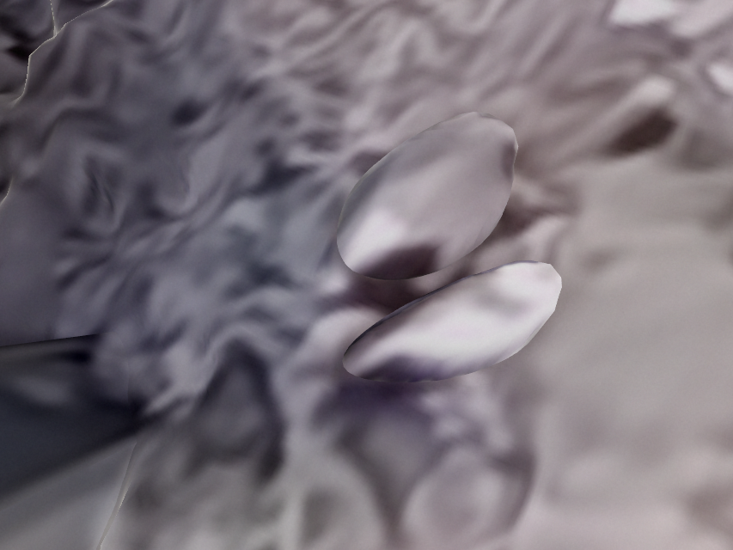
lens-to-spot at 50,310 distance (cm): 13.3
the spot at 169,198 vs the spot at 522,123 nearer: spot at 522,123
d(the loose stone at 428,332, the spot at 356,101) (cm): 8.2
the loose stone at 428,332 depth (cm): 6.8
the spot at 227,192 z distance from camera (cm): 10.8
true distance the spot at 227,192 to the spot at 169,198 (cm): 4.2
the spot at 368,25 depth from viewpoint (cm): 10.0
